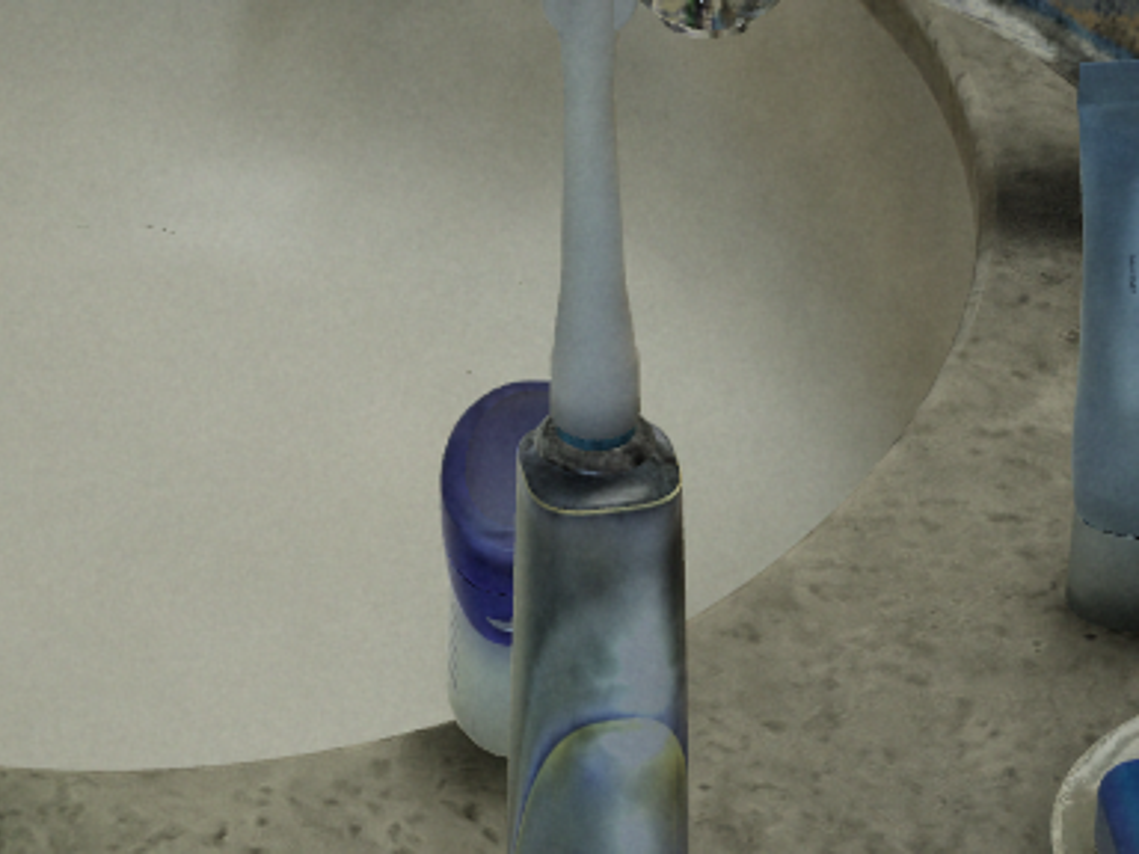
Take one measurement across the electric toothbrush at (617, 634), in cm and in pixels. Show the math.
Actual size ≈ 2.4 cm
Edges: (513, 634), (685, 634)
Size in the image = 685 - 513 = 172 px
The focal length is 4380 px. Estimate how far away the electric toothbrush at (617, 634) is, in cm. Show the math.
Depth = focal length × actual size / size in the image = 4380 × 2.4 / 172 = 61.1 cm
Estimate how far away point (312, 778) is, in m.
0.809
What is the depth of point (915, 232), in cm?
110.2
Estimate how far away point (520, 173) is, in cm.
117.6
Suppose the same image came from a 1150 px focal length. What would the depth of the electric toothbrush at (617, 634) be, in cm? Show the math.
Depth = focal length × actual size / size in the image = 1150 × 2.4 / 172 = 16.0 cm
